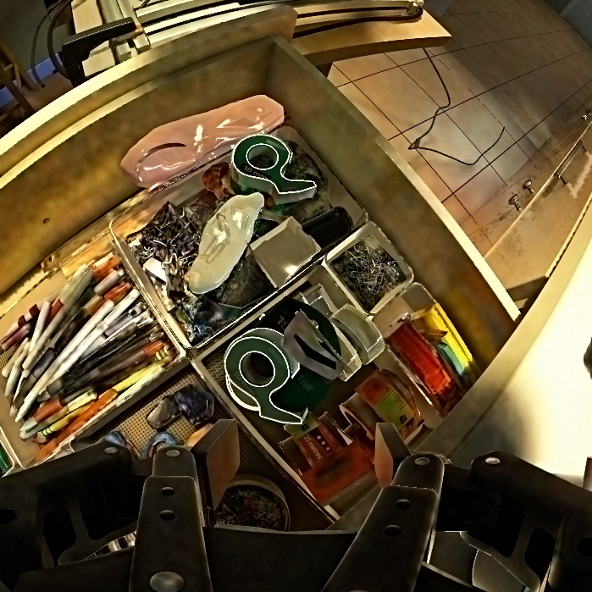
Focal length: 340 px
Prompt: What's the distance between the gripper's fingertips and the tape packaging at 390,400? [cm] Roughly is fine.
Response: Estimated at 18 cm.

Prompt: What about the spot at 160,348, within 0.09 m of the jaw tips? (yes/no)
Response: no

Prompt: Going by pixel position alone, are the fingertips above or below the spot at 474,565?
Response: In the picture, the fingertips are above the spot at 474,565.

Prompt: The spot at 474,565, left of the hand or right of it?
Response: Right, no doubt.

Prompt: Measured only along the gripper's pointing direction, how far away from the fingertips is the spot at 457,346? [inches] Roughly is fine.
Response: Close to 8 in.

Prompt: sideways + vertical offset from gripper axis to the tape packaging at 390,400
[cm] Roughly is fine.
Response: It's 7 cm right and 3 cm down in the gripper's frame.

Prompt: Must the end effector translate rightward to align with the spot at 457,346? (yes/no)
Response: yes

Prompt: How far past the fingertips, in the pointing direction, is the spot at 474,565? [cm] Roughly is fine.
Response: Approx. 1 cm.

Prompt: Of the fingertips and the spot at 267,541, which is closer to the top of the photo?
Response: The fingertips are closer to the top edge than the spot at 267,541.

